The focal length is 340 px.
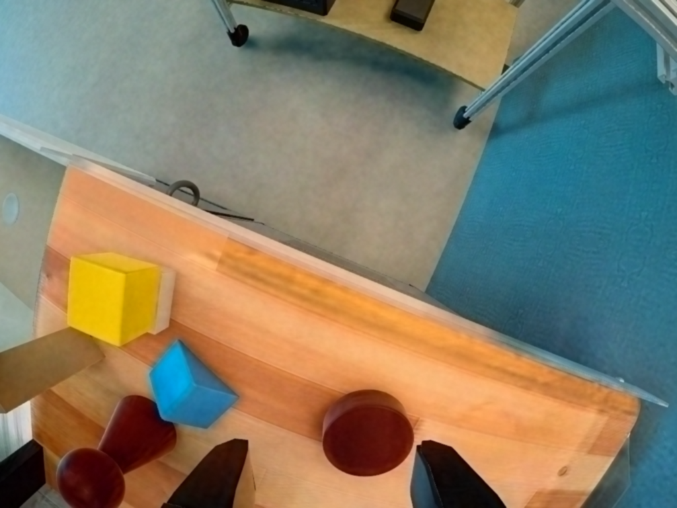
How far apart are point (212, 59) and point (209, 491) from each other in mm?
818

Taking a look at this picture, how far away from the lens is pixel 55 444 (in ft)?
0.492

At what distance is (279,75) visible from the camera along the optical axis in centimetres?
66.1

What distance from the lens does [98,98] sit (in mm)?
656

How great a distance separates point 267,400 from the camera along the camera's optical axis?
14.8cm

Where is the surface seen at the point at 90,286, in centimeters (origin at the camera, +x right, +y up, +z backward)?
(-9.1, -1.2, -10.1)

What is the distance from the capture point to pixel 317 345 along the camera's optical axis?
147 mm

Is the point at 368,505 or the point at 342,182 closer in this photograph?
the point at 368,505

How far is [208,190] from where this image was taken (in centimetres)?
67.4

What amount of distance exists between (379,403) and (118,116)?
33.93 inches

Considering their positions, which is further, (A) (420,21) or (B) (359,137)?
(B) (359,137)

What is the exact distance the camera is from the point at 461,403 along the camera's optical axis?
0.149 meters

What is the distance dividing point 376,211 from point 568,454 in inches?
22.53

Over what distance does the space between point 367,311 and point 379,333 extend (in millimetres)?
11

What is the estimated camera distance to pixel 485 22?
1.610ft

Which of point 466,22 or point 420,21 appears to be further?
point 466,22

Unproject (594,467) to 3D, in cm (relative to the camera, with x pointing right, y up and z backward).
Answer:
(17.7, -14.8, -15.5)
